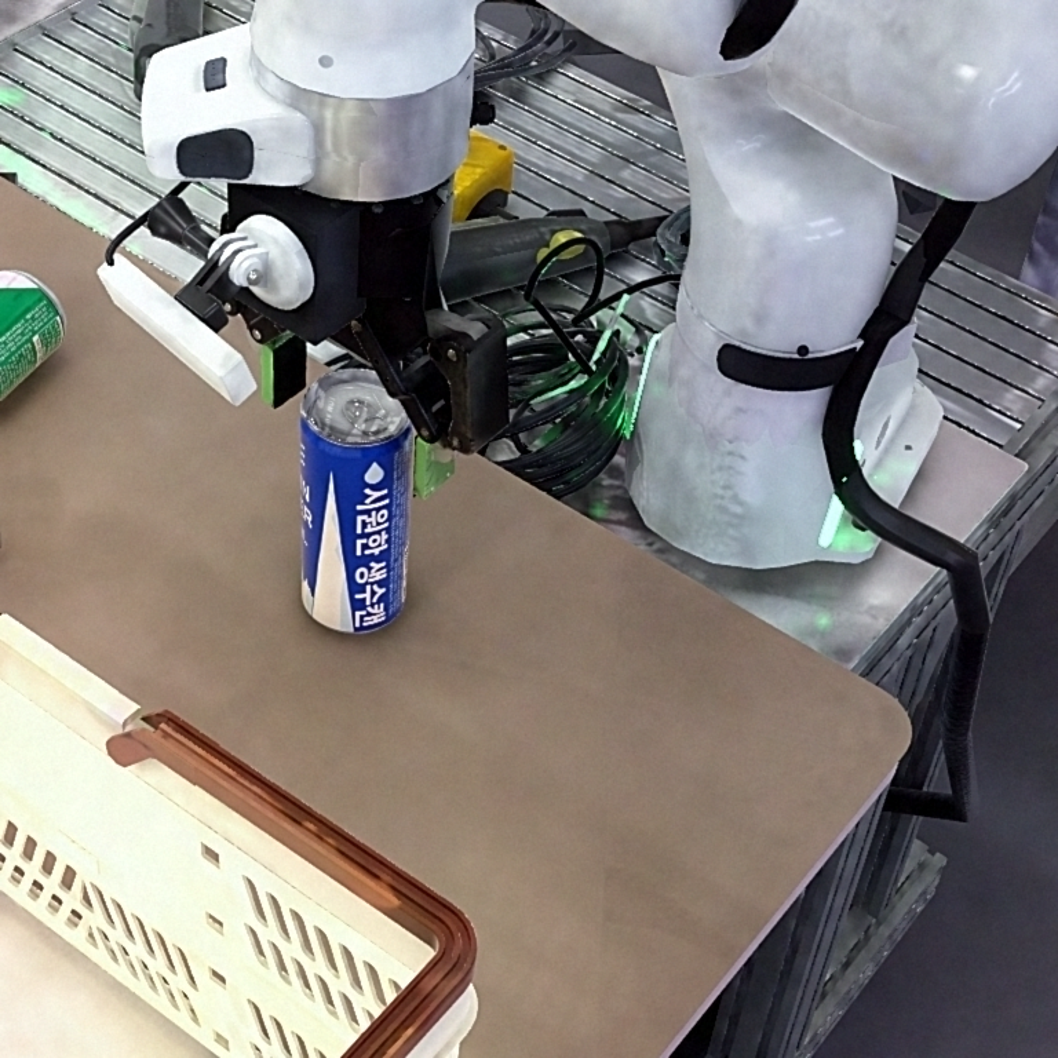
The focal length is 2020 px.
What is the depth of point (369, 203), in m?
0.811
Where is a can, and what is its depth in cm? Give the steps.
Pixel: (356, 500)
Edges: (300, 501), (410, 501)
Span in pixels = 410 − 300 = 110 px
Actual span ≈ 5.2 cm
Distance = focal length × actual span / span in pixels = 2020 × 5.2 / 110 = 95.5 cm
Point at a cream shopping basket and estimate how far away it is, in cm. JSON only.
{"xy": [62, 788], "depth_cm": 76.9}
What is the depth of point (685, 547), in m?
1.198
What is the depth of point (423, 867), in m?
0.913
